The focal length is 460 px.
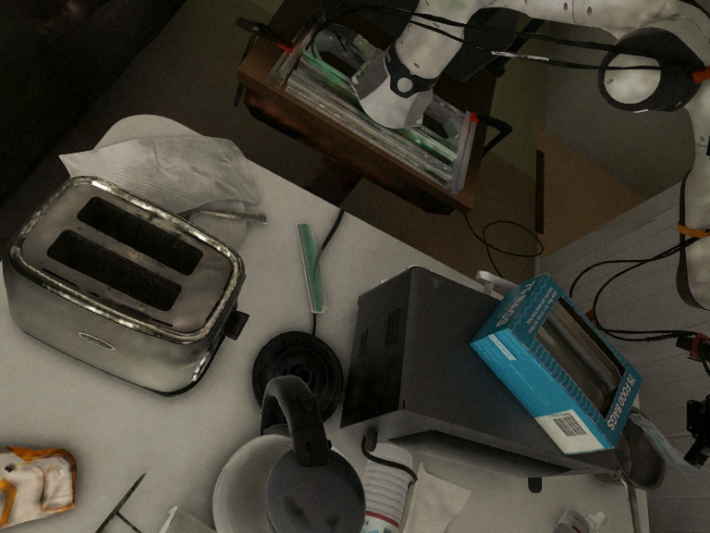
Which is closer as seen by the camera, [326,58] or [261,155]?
[326,58]

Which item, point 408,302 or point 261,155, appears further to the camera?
point 261,155

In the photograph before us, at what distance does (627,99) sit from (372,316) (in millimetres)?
464

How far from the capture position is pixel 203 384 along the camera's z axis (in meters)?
0.651

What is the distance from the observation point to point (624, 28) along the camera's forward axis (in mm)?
656

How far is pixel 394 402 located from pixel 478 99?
40.73 inches

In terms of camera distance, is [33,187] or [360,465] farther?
[33,187]

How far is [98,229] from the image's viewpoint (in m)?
0.569

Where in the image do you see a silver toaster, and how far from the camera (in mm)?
(116,304), 471 mm

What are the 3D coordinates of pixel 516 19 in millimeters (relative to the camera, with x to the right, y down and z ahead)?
(437, -667, 1250)

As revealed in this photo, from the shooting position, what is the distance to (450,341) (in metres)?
0.612

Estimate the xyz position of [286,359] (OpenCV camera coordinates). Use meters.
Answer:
(-0.104, 0.140, 0.696)

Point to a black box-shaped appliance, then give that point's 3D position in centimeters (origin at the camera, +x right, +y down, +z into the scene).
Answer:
(466,407), at (14.0, 17.7, 58.0)

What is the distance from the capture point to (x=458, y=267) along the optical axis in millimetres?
2013

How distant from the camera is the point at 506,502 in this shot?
78.8cm

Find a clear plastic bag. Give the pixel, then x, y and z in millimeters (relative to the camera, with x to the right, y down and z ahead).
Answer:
(655, 440), at (530, 305, 814)

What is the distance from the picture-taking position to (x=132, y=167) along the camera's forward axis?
0.716m

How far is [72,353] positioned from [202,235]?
0.226m

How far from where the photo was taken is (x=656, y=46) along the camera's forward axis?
0.575 metres

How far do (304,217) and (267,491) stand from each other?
0.493 metres

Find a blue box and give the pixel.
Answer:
(577, 377)
